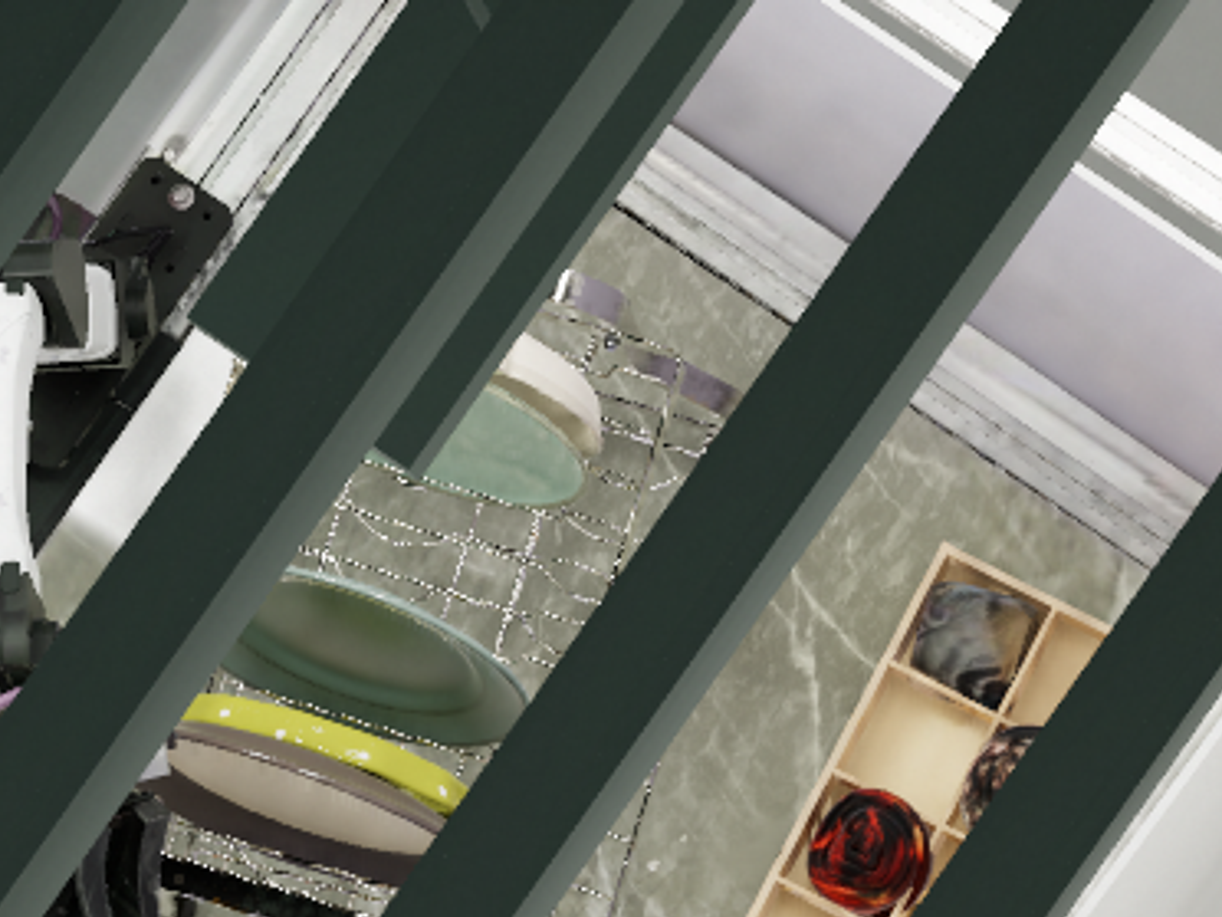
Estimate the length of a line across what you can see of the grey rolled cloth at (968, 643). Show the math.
Physical span ≈ 6.5 cm
Endpoints: (947, 686), (995, 591)
Apparent span = √((995 - 947)² + (686 - 591)²) = 106 px
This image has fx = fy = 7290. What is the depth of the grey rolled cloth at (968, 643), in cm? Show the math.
Depth = focal length · physical span / apparent span = 7290 · 6.5 / 106 = 447.0 cm
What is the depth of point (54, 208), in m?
4.58
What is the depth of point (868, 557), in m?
4.50
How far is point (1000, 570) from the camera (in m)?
4.48
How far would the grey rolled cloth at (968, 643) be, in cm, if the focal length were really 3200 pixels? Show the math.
Depth = focal length · physical span / apparent span = 3200 · 6.5 / 106 = 196.2 cm
